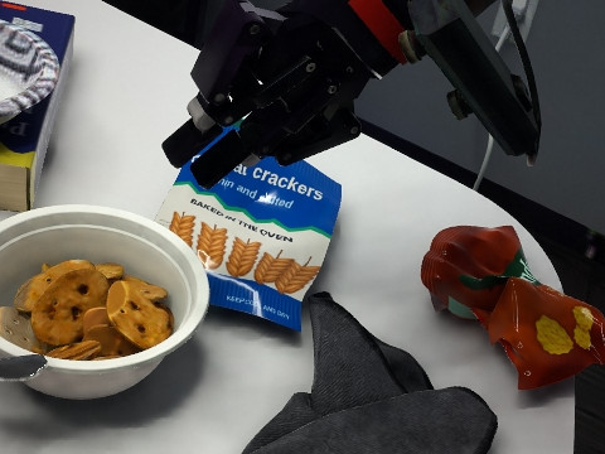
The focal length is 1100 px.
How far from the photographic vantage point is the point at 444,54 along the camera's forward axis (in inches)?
21.83

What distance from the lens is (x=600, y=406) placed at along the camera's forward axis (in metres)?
1.849

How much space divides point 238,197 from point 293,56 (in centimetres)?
22.7

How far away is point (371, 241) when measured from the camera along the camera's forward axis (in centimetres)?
87.7

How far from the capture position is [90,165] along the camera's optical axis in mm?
891

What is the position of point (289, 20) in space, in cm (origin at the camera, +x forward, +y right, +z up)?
(62.0, -0.7, 11.7)

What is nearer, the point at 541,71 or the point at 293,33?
the point at 293,33

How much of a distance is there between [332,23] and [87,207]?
23.3 cm

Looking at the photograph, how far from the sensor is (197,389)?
2.361 feet

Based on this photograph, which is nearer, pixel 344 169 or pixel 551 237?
pixel 344 169

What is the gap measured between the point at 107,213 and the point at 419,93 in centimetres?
154.4

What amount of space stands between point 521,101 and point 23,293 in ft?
1.118

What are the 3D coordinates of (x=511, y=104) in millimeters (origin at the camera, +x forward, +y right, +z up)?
(606, 116, 68)

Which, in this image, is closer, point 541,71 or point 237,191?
point 237,191

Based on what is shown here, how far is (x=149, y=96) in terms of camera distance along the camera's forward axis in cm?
98.8

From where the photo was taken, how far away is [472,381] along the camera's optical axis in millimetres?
770

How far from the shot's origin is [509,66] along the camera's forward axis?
6.858 ft
